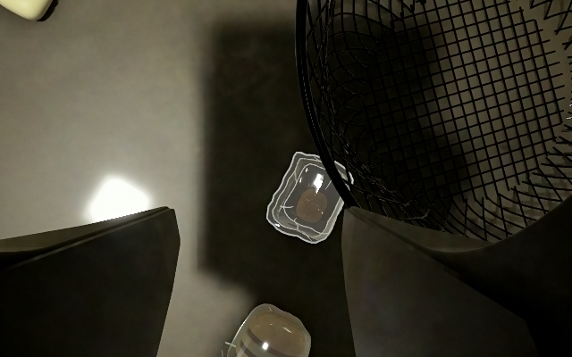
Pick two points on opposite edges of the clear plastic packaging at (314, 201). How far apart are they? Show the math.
Actual span ~ 3.2 cm
Edge pixels: (280, 184), (338, 213)
Span in pixels = sqrt((338 - 280)**2 + (213 - 184)**2) = 65 px
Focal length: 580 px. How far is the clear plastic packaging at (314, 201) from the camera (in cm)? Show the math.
Distance = focal length * actual span / span in pixels = 580 * 3.2 / 65 = 28.6 cm
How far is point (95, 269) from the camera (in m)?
0.078
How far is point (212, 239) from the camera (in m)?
0.274
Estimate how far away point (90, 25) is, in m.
0.262
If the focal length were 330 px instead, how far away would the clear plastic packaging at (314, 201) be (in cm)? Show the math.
Distance = focal length * actual span / span in pixels = 330 * 3.2 / 65 = 16.2 cm
